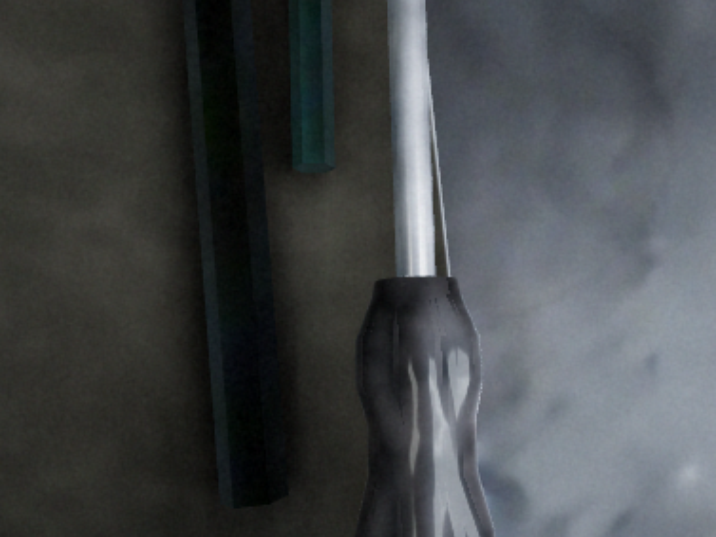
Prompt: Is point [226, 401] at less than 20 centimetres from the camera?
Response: yep

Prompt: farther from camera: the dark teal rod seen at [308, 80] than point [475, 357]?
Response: yep

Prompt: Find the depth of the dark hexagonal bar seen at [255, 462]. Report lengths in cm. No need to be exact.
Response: 11 centimetres

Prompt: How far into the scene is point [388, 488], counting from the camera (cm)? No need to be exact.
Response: 8 centimetres

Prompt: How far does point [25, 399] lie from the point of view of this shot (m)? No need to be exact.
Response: 0.12 metres

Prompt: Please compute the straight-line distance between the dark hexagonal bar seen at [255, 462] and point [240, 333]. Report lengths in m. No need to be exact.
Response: 0.02 metres

